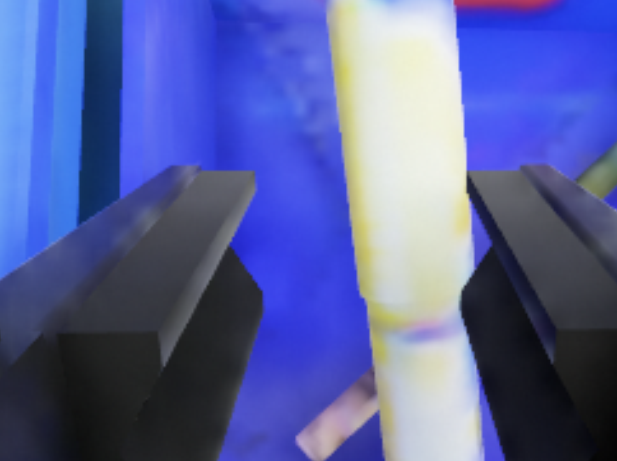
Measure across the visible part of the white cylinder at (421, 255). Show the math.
Actual size ≈ 2.1 cm
Edges: (354, 261), (473, 252)
Apparent size = √((473 − 354)² + (261 − 252)²) = 119 px
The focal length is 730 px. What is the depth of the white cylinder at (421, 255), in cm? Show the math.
Depth = focal length × actual size / apparent size = 730 × 2.1 / 119 = 12.9 cm
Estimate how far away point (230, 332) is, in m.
0.09
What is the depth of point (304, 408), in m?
0.15
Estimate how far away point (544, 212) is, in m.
0.08
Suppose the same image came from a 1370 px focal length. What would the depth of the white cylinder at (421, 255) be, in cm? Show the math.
Depth = focal length × actual size / apparent size = 1370 × 2.1 / 119 = 24.2 cm
